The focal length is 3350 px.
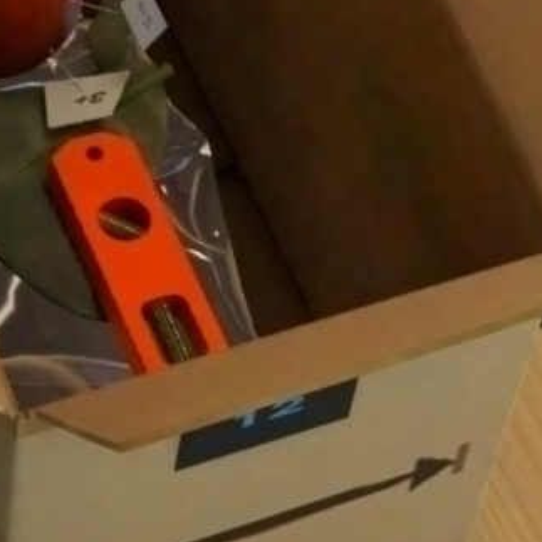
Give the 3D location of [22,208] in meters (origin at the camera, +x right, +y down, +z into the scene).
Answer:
(-0.101, -0.025, 1.362)

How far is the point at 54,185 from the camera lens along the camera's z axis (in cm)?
136.3

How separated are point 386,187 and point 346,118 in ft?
0.133

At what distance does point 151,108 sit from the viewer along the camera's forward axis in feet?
4.639

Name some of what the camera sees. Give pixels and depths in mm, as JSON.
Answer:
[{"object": "spirit level", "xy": [119, 264], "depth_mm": 1336}]

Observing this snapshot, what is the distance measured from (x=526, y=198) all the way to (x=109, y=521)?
0.618 feet

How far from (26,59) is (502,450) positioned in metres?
0.265

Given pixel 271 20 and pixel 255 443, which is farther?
pixel 271 20

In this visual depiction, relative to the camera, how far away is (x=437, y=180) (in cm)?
127.6

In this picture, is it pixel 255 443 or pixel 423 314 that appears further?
pixel 255 443

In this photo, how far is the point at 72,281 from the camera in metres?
1.345

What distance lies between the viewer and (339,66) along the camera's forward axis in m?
1.348

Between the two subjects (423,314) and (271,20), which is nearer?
(423,314)

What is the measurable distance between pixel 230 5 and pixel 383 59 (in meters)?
0.169

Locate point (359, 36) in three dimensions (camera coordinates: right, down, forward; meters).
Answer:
(0.035, -0.092, 1.318)

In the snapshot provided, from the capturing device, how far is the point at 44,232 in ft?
4.452

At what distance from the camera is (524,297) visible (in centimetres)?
108.7

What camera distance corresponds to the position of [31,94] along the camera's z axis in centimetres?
140.3
